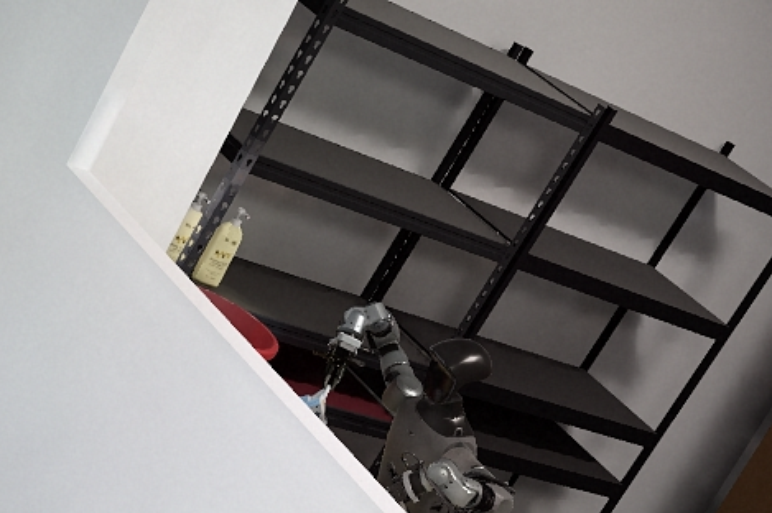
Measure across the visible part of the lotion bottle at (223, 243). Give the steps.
Actual size: about 20.6 cm
Endpoints: (202, 284), (242, 208)
Size in the image = sqrt((242 - 202)^2 + (284 - 208)^2) = 86 px
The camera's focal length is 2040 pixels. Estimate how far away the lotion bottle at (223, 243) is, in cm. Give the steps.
Distance from the camera = focal length * actual size / size in the image = 2040 * 20.6 / 86 = 488.7 cm
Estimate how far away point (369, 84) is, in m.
5.301
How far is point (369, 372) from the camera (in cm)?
566.5
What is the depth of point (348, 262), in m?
5.567
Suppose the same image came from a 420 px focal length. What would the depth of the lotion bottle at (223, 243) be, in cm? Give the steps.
Distance from the camera = focal length * actual size / size in the image = 420 * 20.6 / 86 = 100.6 cm
